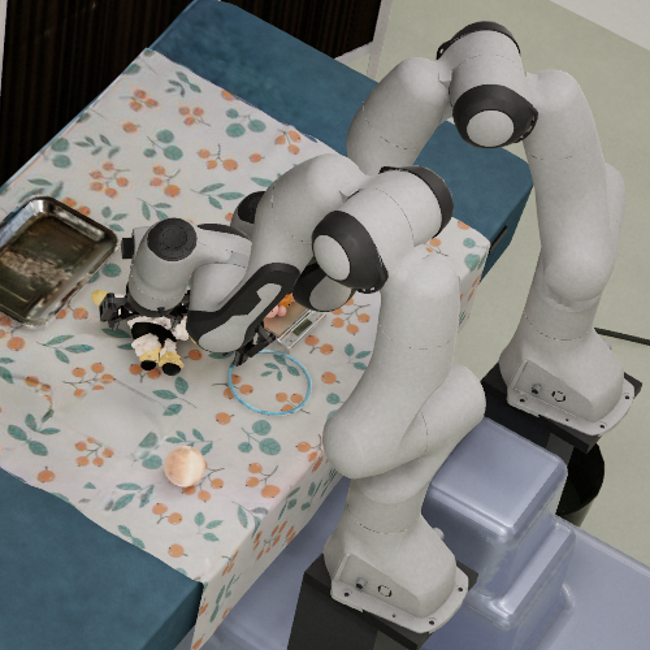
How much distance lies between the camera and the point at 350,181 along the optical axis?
3.850 m

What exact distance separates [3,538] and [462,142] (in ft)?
3.896

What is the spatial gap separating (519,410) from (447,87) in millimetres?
647

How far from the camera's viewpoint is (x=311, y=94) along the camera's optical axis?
4.939m

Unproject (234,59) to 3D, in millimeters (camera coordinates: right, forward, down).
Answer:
(-159, 4971, -467)

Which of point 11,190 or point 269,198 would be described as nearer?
point 269,198

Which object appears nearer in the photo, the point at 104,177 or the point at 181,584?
the point at 181,584

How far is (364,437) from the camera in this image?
392.5 centimetres

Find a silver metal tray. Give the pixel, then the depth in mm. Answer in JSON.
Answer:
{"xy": [34, 243], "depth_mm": 4612}

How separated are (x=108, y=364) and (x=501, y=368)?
0.630m

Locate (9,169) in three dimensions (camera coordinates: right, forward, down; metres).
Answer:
(-0.589, 5.283, -0.290)

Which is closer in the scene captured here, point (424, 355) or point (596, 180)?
point (424, 355)

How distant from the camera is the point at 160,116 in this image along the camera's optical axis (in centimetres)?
485.0

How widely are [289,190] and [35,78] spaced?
1.384 metres

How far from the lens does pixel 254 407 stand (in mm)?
4442

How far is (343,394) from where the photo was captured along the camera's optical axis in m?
4.492

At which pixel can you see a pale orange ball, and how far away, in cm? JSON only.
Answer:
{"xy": [185, 458], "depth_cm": 428.5}

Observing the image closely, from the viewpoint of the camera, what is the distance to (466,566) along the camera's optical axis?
427.2 cm

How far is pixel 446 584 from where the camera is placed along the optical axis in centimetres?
418.9
